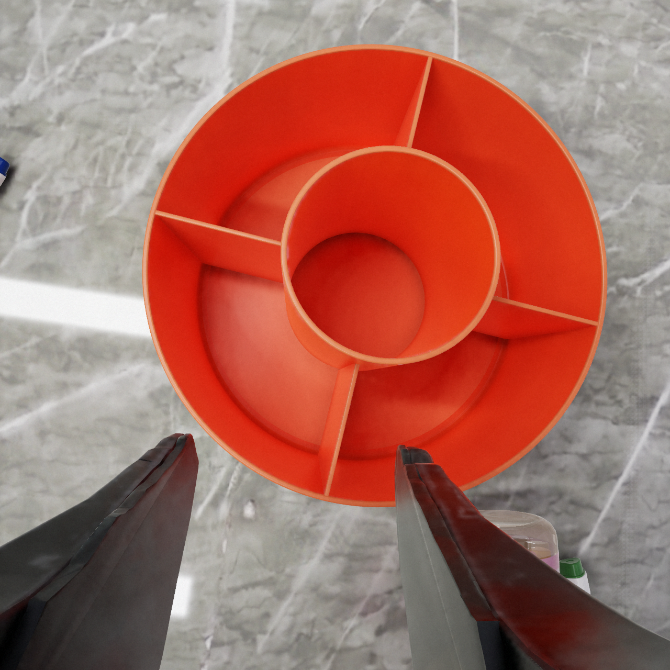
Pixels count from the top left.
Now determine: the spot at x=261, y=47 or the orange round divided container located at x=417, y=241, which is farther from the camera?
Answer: the spot at x=261, y=47
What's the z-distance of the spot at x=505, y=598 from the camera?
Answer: about 7.9 cm
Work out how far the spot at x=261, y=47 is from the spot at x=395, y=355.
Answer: about 15.9 cm
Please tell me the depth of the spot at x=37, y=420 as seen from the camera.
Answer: about 29.6 cm
